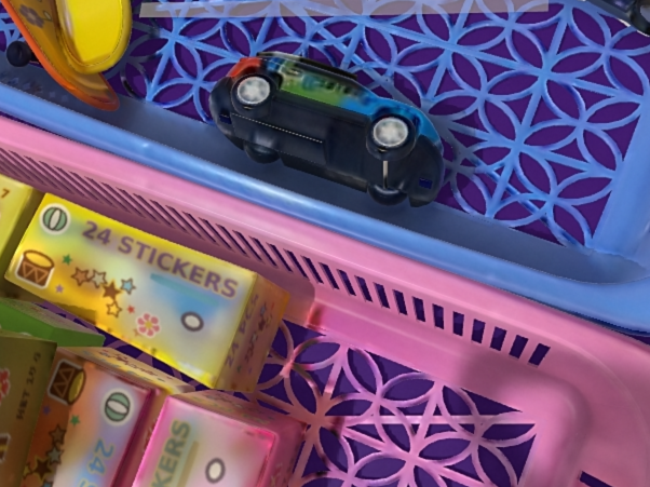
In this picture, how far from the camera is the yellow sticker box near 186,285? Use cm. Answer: 21.3 cm
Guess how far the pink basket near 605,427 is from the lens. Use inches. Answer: 7.8 in
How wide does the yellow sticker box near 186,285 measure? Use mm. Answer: 28 mm
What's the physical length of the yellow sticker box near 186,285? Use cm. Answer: 7.3 cm
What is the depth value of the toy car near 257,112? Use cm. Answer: 22.2 cm
